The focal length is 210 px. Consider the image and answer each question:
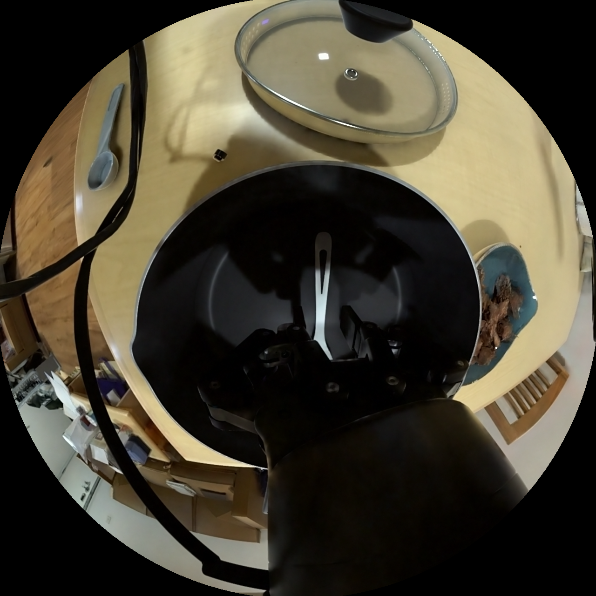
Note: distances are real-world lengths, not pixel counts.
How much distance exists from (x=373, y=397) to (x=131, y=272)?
224mm

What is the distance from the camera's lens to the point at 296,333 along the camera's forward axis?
0.118 metres

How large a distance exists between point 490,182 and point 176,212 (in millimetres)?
334

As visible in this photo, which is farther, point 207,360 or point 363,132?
point 207,360

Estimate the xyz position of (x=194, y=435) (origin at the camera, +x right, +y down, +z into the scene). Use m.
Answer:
(-0.073, 0.096, 0.111)

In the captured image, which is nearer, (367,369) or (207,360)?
(367,369)

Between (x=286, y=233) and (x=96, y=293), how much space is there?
0.233 m

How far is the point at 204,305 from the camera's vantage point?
6.61 inches

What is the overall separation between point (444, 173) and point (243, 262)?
210mm

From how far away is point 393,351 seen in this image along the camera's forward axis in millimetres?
123

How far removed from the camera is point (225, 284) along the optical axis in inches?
6.53

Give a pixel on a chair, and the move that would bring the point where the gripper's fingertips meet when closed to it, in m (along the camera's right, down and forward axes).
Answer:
(497, 420), offset (0.598, 0.362, 0.170)

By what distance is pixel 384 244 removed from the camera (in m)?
0.159

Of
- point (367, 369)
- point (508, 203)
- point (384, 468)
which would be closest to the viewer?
point (384, 468)

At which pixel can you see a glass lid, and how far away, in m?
(295, 70), 0.080 m

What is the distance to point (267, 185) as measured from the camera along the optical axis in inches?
3.24

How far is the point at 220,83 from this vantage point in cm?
10.5

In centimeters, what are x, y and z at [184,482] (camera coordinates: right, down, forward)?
(-91.0, 147.2, 101.1)

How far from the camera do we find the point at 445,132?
0.408ft
